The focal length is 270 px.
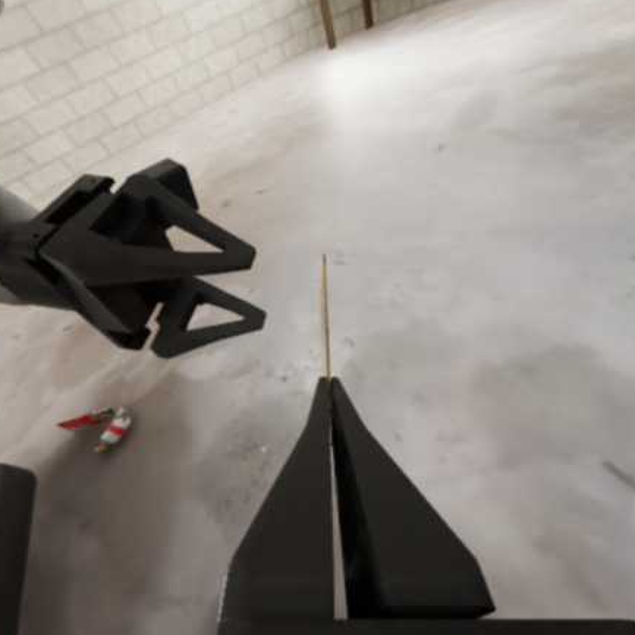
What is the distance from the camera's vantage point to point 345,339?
379mm

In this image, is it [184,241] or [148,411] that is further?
[184,241]

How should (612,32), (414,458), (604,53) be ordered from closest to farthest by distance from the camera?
(414,458)
(604,53)
(612,32)

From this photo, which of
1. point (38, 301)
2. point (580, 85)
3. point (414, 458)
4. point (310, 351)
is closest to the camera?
point (38, 301)

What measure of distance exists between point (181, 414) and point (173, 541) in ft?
0.477

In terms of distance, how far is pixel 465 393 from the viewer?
29.0cm

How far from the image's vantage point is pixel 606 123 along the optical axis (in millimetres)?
511

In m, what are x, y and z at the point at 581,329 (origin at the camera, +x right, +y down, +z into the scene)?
(0.276, 0.012, 0.297)

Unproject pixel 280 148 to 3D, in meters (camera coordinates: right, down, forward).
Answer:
(-0.150, -0.665, 1.056)

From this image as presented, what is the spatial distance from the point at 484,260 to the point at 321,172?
56.0cm

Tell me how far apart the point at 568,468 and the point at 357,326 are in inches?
9.54

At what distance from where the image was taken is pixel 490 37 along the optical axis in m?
1.133

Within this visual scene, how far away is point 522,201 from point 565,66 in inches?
24.83

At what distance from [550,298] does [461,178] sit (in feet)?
1.089

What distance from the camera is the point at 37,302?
0.527 ft

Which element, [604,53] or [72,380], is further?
[604,53]

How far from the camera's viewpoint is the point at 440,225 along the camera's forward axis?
0.472 metres

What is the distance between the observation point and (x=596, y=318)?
299 millimetres

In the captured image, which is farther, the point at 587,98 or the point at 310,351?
the point at 587,98

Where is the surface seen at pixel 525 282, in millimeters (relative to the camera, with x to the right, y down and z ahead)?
(260, -45, 352)

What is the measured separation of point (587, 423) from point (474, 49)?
1.500 meters

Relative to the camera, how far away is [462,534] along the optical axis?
224mm

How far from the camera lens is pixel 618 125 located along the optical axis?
1.633 ft
